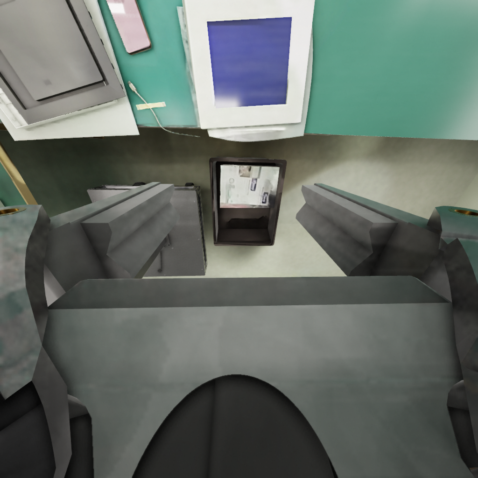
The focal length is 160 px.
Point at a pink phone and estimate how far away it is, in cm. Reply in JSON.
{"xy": [123, 13], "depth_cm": 37.9}
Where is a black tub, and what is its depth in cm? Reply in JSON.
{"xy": [255, 226], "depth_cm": 114.0}
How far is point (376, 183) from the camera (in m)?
1.316
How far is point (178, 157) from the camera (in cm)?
115.2
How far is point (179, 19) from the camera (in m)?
0.387
